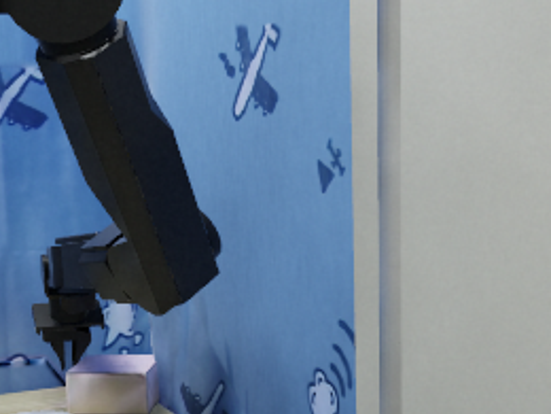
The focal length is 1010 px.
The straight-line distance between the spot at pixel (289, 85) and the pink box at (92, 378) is 0.57 m.
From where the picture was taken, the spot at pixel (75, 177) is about 1.62 m away.
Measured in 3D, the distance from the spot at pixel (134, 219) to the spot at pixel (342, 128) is 0.24 m.
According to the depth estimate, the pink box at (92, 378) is 1.43 m from the camera.
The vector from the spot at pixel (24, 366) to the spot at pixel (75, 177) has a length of 0.32 m.
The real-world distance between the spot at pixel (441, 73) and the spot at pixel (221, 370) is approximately 1.08 m.
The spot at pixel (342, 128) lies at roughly 1.00 m from the camera.
